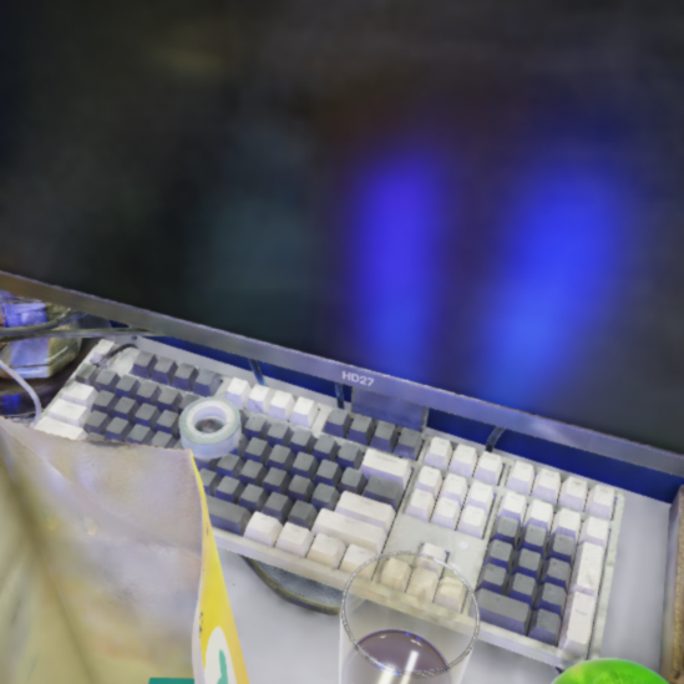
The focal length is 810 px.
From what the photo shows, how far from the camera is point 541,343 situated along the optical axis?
1.392 feet

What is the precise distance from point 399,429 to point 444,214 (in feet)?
0.848

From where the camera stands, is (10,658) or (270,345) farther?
(270,345)

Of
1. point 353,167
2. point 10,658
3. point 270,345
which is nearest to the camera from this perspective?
point 10,658

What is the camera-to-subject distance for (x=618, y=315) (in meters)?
0.399

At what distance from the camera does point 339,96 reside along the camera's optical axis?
37.6cm

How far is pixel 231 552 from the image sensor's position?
1.926 feet

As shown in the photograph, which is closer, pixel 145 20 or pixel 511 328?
pixel 145 20

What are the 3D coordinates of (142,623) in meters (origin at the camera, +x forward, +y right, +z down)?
(0.373, -0.093, 0.131)

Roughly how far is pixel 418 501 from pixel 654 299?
24.3 cm

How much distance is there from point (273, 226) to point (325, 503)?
0.223 metres

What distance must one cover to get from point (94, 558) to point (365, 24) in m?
0.262

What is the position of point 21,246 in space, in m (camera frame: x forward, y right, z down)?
(0.510, -0.202, -0.061)

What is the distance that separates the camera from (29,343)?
0.645 meters

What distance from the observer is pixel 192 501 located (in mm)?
315

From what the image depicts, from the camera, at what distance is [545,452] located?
66.2 centimetres

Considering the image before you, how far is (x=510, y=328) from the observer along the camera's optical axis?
1.394ft

